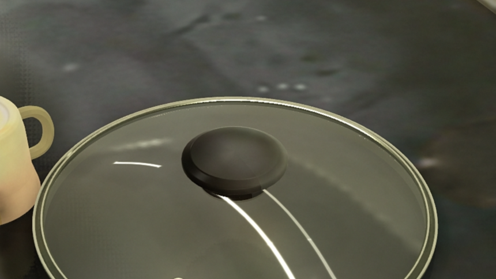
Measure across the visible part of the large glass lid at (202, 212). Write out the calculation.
Physical span ~ 23.6 cm
Opposite edges: (33, 212), (436, 212)
Apparent span = 436 - 33 = 403 px
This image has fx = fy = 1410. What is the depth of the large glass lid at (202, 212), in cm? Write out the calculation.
Distance = focal length * physical span / apparent span = 1410 * 23.6 / 403 = 82.6 cm
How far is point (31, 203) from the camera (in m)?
0.84
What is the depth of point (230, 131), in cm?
81.6
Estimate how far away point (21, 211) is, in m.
0.83
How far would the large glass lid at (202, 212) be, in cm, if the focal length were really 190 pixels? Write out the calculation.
Distance = focal length * physical span / apparent span = 190 * 23.6 / 403 = 11.1 cm
